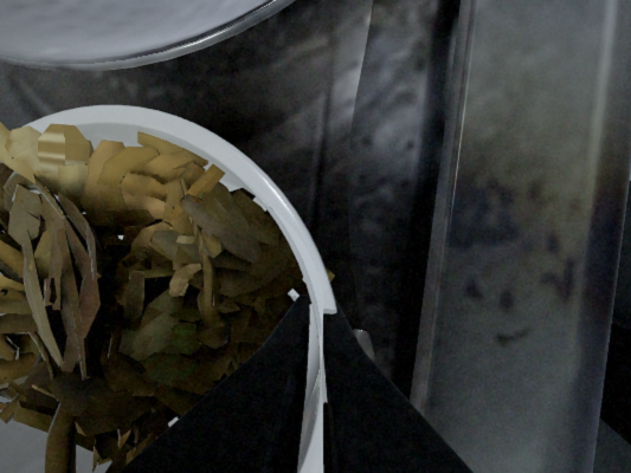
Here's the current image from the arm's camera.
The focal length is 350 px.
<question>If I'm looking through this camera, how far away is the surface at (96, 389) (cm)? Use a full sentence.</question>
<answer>The distance from the camera to the surface at (96, 389) is 10 cm.</answer>
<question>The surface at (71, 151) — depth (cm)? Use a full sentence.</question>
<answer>From the lens, the surface at (71, 151) is about 11 cm away.</answer>
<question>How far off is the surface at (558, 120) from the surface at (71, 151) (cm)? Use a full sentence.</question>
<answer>The distance separating the surface at (71, 151) and the surface at (558, 120) is roughly 17 cm.</answer>
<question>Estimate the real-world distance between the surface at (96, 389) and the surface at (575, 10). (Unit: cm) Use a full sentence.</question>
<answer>The 3D distance between the surface at (96, 389) and the surface at (575, 10) comes to 21 cm.</answer>
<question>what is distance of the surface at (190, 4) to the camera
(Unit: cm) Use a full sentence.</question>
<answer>By my estimate, the surface at (190, 4) is 16 cm from the camera.</answer>
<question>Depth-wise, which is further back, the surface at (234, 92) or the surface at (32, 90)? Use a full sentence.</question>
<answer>Of the two, the surface at (234, 92) and the surface at (32, 90), the farther is the surface at (32, 90).</answer>
